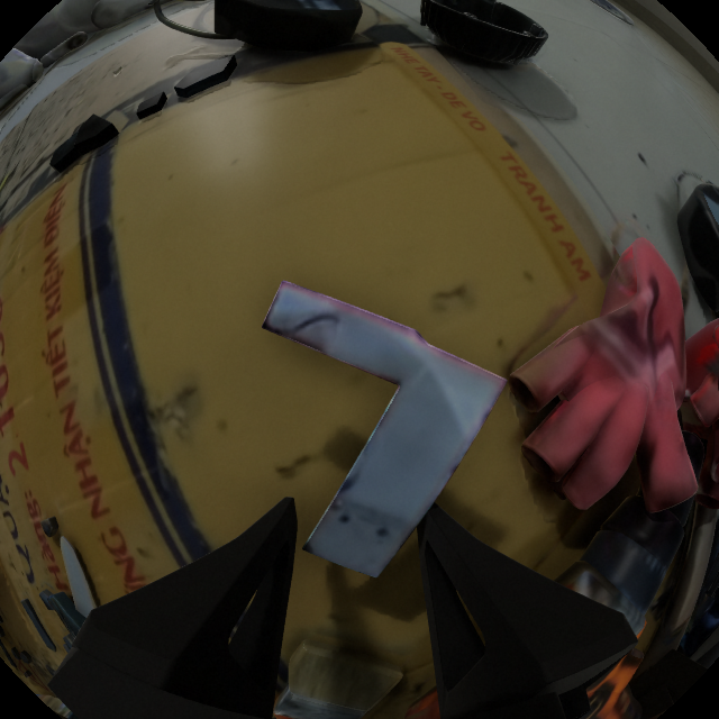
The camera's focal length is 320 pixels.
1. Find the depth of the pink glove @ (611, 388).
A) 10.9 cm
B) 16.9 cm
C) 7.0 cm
A
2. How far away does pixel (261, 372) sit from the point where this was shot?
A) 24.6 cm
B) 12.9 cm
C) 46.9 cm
B
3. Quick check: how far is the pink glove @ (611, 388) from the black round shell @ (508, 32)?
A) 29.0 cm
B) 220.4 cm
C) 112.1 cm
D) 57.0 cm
A
